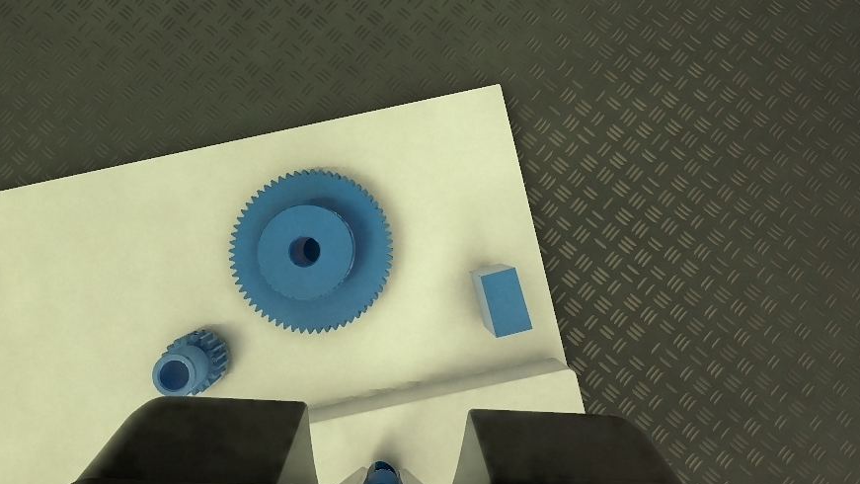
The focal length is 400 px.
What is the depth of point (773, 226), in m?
0.167
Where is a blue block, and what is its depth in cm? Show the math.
Location: (503, 321)
Opposite edges: (491, 265), (510, 334)
Apparent size = √((510 - 491)² + (334 - 265)²) = 72 px
Actual size ≈ 2.4 cm
Depth = focal length · actual size / apparent size = 400 · 2.4 / 72 = 13.3 cm
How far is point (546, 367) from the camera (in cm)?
14.9
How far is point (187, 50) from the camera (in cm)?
17.8
